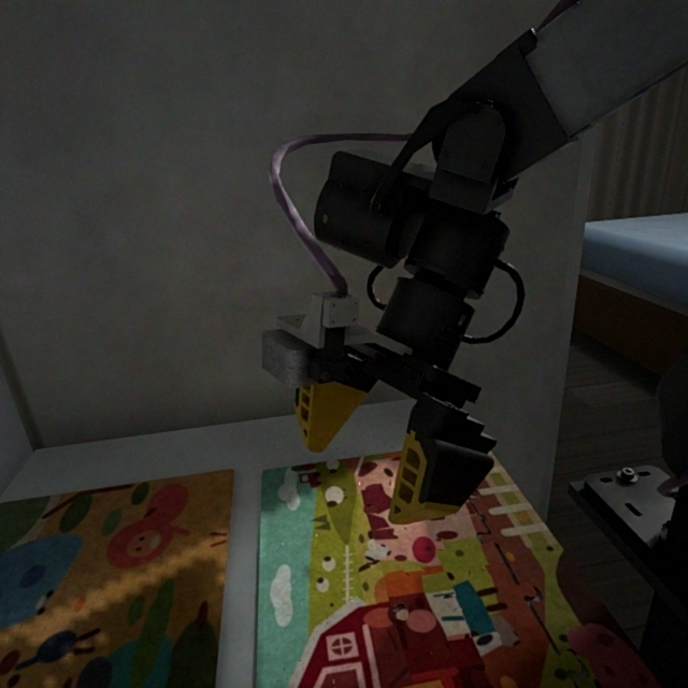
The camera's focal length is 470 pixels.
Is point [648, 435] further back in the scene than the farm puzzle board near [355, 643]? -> yes
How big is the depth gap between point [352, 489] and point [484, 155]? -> 186 millimetres
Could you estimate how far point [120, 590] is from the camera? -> 349 millimetres
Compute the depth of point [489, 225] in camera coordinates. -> 297 millimetres
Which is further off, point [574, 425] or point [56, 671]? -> point [574, 425]
